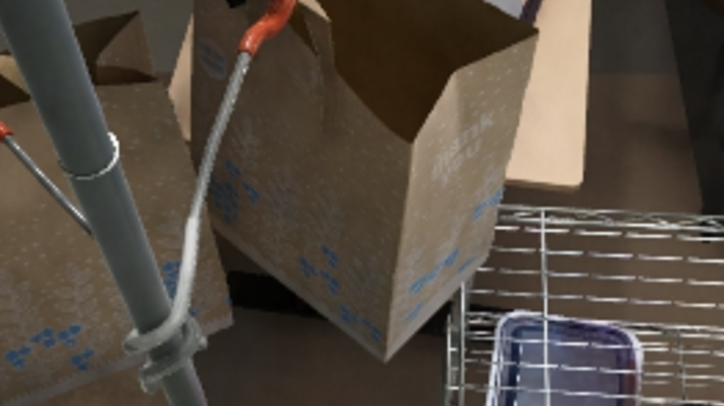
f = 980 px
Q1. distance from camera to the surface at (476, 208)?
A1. 37.8 inches.

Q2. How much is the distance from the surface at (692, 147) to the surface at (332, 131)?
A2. Somewhere around 71.3 inches.

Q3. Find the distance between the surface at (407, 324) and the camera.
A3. Depth: 39.2 inches.

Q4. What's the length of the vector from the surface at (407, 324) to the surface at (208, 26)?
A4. Estimated: 13.9 inches.

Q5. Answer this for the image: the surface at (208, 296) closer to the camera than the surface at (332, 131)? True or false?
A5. false

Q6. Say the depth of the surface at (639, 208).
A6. I'd say 94.4 inches.

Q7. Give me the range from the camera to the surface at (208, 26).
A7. The camera is 36.0 inches from the surface at (208, 26).

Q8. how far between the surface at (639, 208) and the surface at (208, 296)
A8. ~62.3 inches

